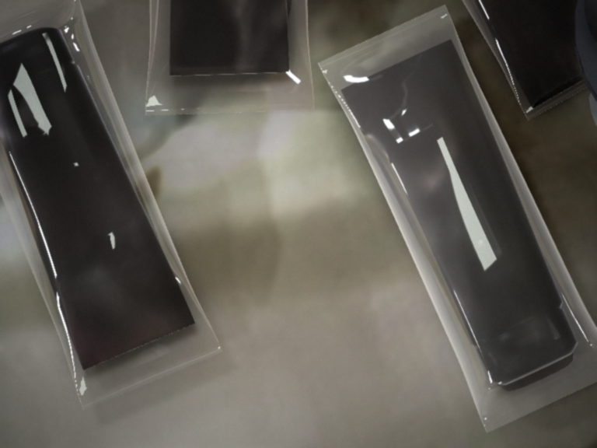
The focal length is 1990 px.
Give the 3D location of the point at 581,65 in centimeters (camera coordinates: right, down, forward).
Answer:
(8.0, -4.5, 56.0)

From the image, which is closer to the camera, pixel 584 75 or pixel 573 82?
pixel 584 75

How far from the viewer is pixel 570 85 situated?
2.637ft

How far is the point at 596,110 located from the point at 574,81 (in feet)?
0.76

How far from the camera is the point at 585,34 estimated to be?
0.56 metres

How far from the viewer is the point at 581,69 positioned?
0.56m

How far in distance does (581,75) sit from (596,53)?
253 mm

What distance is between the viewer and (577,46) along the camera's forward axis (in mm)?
557

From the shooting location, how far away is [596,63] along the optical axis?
0.55 meters

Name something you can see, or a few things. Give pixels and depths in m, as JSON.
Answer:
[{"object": "bagged tube", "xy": [450, 213], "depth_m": 0.783}]

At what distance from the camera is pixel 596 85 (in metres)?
0.55

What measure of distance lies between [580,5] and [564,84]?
0.25m

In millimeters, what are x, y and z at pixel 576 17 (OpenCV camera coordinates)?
(78, -58, 557)

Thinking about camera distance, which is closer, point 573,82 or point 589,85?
point 589,85

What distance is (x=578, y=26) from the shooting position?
0.56 metres

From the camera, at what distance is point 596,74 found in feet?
1.81

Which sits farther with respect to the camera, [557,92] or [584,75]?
[557,92]
